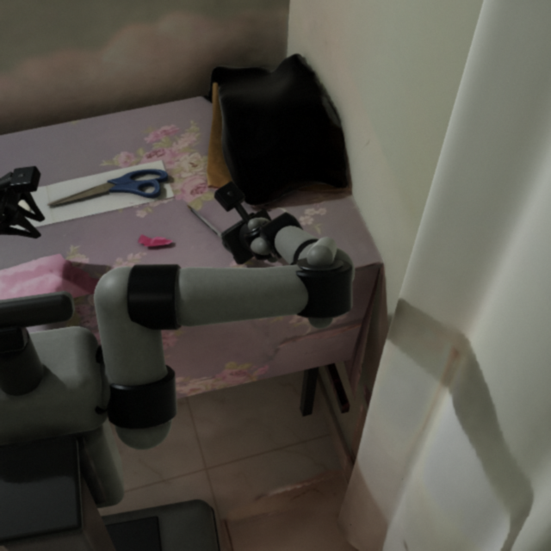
Say how far the spot at (59, 384) is from the blue handled scissors located at (135, 187). No need to be exact. 0.7 m
Estimate how far from the lens the spot at (234, 548) is. No need to be exact. 2.2 m
How far does the spot at (59, 384) lie from the point of view of this shot? No need to be exact. 1.1 m
Tell me the depth offset from the spot at (546, 438) to the blue handled scissors located at (135, 187). No need to be exact. 0.7 m
Is the spot at (256, 141) further away from the camera than the spot at (165, 540)? Write 1 for yes and 0 for no. 0
depth from camera for the spot at (72, 361)
No need to be exact. 1.1 m
What distance separates the spot at (546, 438) from the spot at (45, 187)? No need to be exact. 1.1 m
